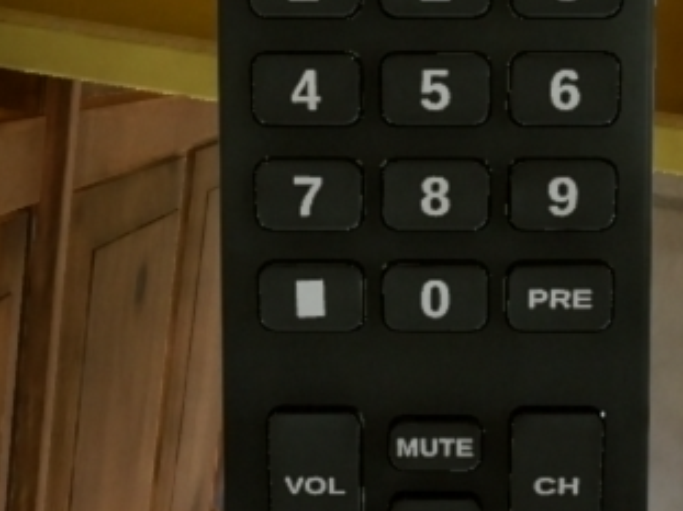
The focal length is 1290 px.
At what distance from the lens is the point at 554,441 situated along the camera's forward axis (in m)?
0.126

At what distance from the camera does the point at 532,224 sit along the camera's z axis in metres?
0.123

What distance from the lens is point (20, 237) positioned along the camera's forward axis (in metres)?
0.462

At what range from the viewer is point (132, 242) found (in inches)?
23.23

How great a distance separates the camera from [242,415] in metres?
0.130

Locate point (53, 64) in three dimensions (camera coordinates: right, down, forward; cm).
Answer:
(-6.8, -4.5, 31.8)

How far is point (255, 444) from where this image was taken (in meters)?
0.130

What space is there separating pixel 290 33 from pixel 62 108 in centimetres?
36.5

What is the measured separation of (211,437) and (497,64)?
2.612ft

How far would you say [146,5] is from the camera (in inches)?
17.03

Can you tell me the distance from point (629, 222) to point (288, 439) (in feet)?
0.130

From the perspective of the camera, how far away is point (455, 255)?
0.413 ft

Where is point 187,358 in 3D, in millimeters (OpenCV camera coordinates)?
(-91, 61, 772)

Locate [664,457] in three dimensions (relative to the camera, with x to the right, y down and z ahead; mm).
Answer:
(275, 172, 1077)

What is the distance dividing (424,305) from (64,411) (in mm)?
431

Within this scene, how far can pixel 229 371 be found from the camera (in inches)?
5.10
